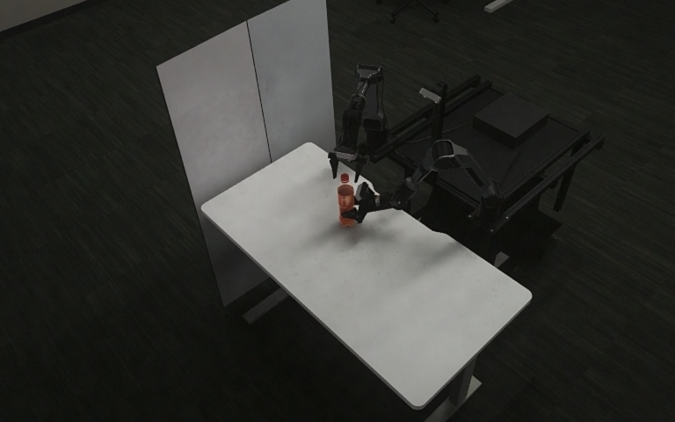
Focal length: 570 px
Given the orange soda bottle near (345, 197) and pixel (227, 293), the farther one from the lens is pixel (227, 293).
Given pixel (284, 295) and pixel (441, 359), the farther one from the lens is pixel (284, 295).
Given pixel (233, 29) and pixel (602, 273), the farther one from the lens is pixel (602, 273).
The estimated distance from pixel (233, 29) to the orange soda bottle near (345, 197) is seventy-three centimetres.
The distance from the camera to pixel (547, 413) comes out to two hundred forty-six centimetres.
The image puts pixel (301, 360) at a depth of two hundred sixty-eight centimetres.
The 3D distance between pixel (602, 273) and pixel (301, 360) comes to one hundred sixty centimetres.
